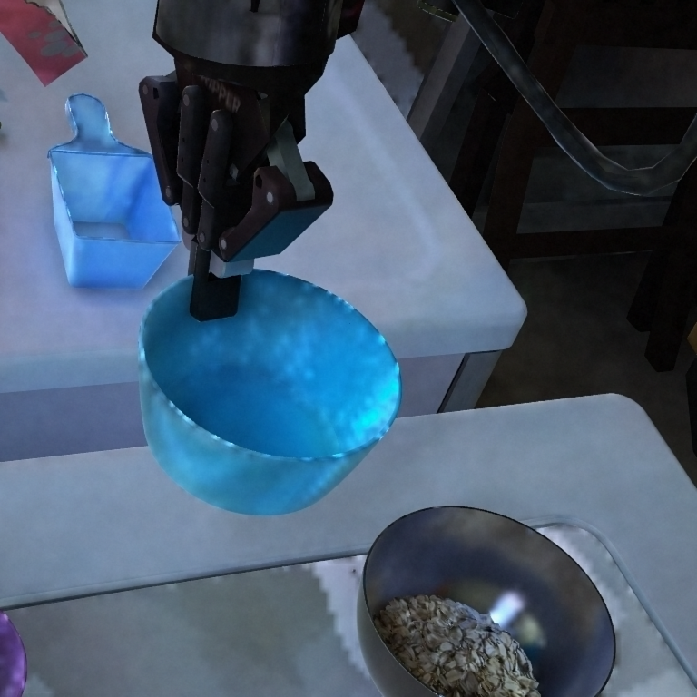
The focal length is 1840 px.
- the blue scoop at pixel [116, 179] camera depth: 102.0 centimetres
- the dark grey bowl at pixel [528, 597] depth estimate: 87.6 centimetres
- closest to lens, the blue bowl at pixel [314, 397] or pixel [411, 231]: the blue bowl at pixel [314, 397]
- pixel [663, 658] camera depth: 92.1 centimetres
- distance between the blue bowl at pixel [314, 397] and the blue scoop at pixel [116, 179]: 23.2 centimetres
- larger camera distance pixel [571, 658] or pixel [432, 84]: pixel [432, 84]
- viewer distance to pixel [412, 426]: 98.7 centimetres
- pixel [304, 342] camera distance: 85.1 centimetres
